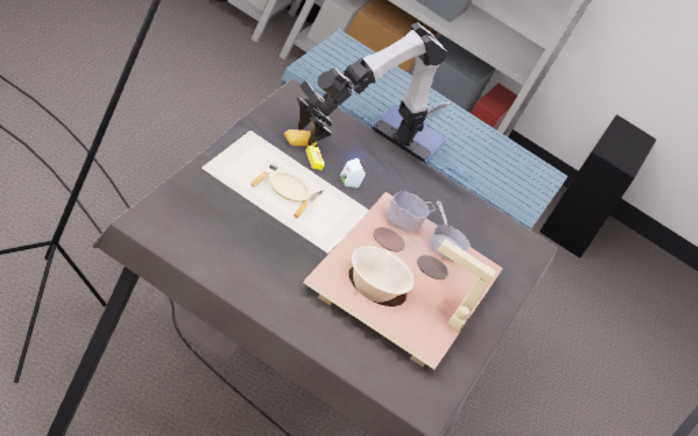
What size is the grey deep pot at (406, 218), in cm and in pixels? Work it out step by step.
Real size ≈ 12.1 cm
Edge pixels: (388, 200), (423, 222)
Size in pixels = √((423 - 388)² + (222 - 200)²) = 41 px
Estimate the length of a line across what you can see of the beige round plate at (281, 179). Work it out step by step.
Real size ≈ 12.7 cm
Edge pixels: (271, 174), (307, 198)
Size in pixels = √((307 - 271)² + (198 - 174)²) = 43 px
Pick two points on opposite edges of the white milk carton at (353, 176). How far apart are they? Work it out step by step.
Real size ≈ 8.2 cm
Edge pixels: (346, 162), (358, 186)
Size in pixels = √((358 - 346)² + (186 - 162)²) = 27 px
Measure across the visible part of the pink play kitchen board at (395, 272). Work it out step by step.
Real size ≈ 42.2 cm
Edge pixels: (343, 238), (467, 320)
Size in pixels = √((467 - 343)² + (320 - 238)²) = 149 px
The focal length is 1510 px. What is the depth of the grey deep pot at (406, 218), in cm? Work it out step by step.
Depth = focal length × real size / size in pixels = 1510 × 12.1 / 41 = 445.6 cm
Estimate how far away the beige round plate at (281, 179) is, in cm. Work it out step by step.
Depth = focal length × real size / size in pixels = 1510 × 12.7 / 43 = 446.0 cm
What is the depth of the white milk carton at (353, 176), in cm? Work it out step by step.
Depth = focal length × real size / size in pixels = 1510 × 8.2 / 27 = 458.6 cm
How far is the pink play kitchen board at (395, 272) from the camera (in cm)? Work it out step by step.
Depth = focal length × real size / size in pixels = 1510 × 42.2 / 149 = 427.7 cm
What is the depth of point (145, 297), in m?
5.02
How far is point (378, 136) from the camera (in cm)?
481.1
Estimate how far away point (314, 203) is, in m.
4.35
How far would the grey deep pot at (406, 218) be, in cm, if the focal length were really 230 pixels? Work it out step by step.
Depth = focal length × real size / size in pixels = 230 × 12.1 / 41 = 67.9 cm
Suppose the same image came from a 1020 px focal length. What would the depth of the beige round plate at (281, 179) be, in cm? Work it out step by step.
Depth = focal length × real size / size in pixels = 1020 × 12.7 / 43 = 301.3 cm
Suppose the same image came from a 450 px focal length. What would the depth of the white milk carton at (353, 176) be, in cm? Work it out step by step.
Depth = focal length × real size / size in pixels = 450 × 8.2 / 27 = 136.7 cm
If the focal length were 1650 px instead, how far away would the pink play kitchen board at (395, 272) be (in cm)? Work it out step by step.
Depth = focal length × real size / size in pixels = 1650 × 42.2 / 149 = 467.3 cm
